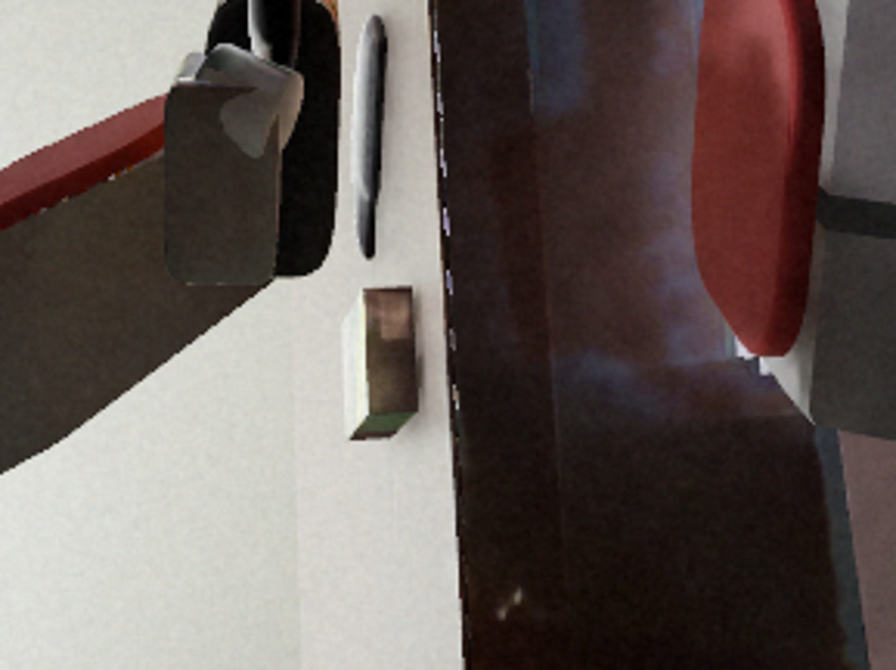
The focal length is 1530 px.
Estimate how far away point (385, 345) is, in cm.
71.0
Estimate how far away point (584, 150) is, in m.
0.667
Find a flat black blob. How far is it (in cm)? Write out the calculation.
Location: (367, 75)
Edges: (361, 254), (373, 12)
Apparent size = sqrt((373 - 361)^2 + (254 - 12)^2) = 242 px
Physical size: about 13.5 cm
Depth = focal length * physical size / apparent size = 1530 * 13.5 / 242 = 85.4 cm
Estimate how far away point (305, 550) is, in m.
1.320
